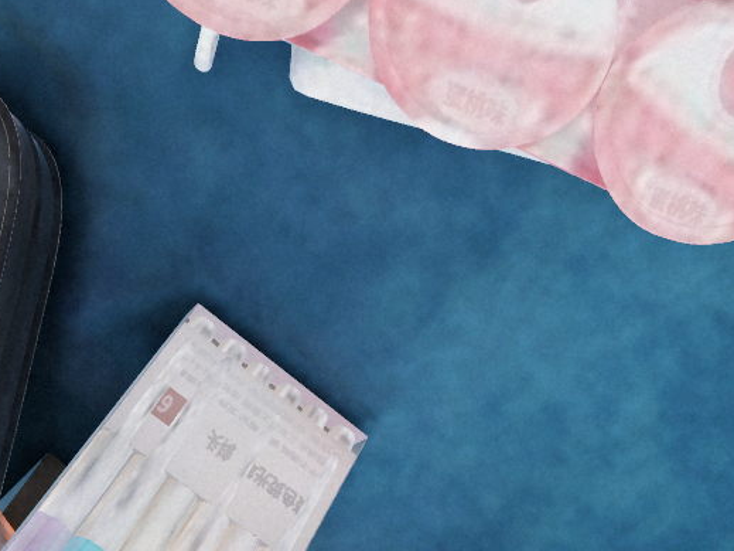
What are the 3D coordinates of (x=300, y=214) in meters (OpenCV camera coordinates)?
(-0.026, -0.024, 0.379)

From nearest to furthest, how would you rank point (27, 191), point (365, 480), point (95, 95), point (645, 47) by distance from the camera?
point (645, 47)
point (27, 191)
point (95, 95)
point (365, 480)

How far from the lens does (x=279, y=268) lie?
387 mm

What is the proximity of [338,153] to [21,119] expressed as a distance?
12.2cm

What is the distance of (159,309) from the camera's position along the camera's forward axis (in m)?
0.395

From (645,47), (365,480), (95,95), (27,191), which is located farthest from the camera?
(365,480)

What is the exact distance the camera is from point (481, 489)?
0.414m

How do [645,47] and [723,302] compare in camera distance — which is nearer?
[645,47]

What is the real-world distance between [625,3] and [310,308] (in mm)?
179

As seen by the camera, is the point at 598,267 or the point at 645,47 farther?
the point at 598,267

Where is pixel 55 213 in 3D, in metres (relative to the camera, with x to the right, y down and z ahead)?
(-0.117, -0.023, 0.363)

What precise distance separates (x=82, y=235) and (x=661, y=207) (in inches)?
9.02

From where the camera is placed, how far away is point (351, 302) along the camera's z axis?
0.390 metres

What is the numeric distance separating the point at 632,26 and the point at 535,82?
0.121ft

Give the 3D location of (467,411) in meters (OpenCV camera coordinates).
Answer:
(0.043, 0.059, 0.402)

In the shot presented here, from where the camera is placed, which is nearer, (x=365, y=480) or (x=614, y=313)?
(x=614, y=313)

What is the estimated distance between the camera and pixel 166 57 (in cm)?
36.3

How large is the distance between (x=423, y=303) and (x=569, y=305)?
60 mm

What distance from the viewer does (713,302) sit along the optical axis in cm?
38.1

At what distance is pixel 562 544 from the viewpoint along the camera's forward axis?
0.421m

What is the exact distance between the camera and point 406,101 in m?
0.274

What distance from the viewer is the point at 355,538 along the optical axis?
0.425 m

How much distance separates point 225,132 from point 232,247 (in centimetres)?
4.6
